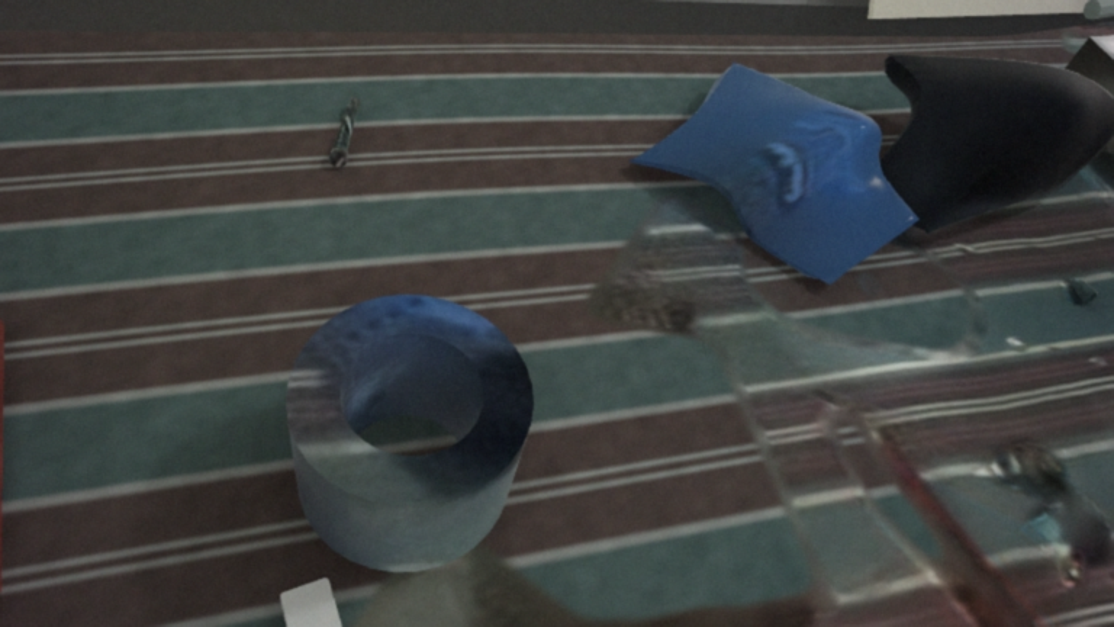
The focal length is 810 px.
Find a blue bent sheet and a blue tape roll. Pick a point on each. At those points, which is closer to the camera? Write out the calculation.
Blue bent sheet: at (808, 192), depth ≈ 34.4 cm
Blue tape roll: at (421, 335), depth ≈ 23.5 cm
Compare the depths: 23.5 < 34.4
Closer: blue tape roll
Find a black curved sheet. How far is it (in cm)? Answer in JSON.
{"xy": [934, 164], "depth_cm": 35.5}
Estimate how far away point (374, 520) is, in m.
0.209
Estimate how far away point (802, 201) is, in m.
0.344
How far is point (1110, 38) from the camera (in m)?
0.447
